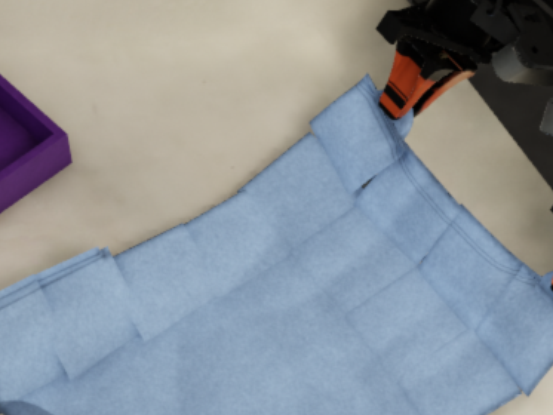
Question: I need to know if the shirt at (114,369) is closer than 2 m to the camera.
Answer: no

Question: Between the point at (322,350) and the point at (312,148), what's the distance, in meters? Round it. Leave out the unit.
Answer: 0.2

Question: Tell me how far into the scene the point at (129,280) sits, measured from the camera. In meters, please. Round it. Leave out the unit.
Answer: 2.5

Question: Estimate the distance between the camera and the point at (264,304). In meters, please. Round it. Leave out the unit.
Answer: 2.5

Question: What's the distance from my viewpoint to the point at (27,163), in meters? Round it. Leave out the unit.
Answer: 2.5

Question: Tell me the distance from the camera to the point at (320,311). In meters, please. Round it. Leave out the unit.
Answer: 2.5

